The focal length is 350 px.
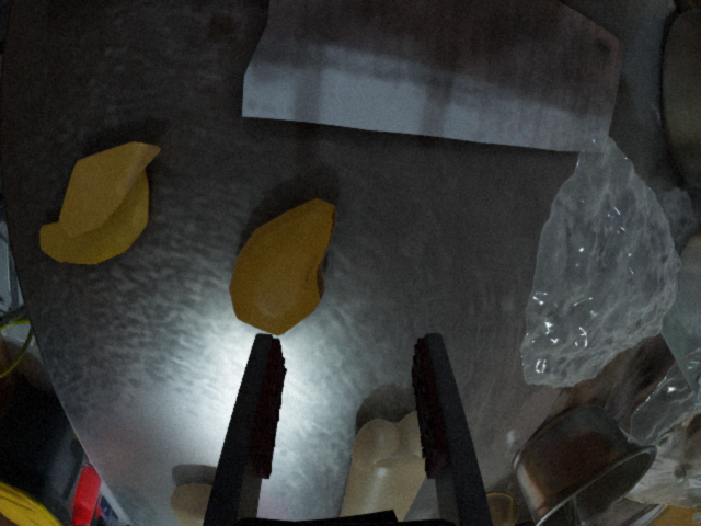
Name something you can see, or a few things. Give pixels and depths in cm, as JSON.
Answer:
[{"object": "small metal container", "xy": [574, 450], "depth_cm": 22.2}, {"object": "crumpled clear plastic wrap", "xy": [590, 258], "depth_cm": 17.3}, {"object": "yellow slice", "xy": [53, 238], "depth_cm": 13.1}]

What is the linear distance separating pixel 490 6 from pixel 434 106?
0.185ft

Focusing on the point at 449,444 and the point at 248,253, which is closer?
the point at 449,444

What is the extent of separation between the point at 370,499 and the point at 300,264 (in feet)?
0.572

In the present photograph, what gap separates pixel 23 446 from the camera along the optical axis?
0.785m

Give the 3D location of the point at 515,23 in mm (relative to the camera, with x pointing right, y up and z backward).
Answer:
(74, 108, -123)

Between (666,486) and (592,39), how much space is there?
1.395 feet

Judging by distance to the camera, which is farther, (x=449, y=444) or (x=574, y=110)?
(x=574, y=110)

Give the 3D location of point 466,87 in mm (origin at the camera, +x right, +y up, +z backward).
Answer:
(49, 75, -133)

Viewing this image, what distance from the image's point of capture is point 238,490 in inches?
2.49

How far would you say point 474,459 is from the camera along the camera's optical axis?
0.069m

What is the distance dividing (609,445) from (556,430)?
5.2 centimetres

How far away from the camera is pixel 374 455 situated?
187 millimetres

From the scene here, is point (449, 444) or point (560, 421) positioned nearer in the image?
point (449, 444)

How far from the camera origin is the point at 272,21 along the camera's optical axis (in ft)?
0.363

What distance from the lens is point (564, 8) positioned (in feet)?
0.395

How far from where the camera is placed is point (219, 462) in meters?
0.069

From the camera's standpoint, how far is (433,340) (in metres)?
0.103
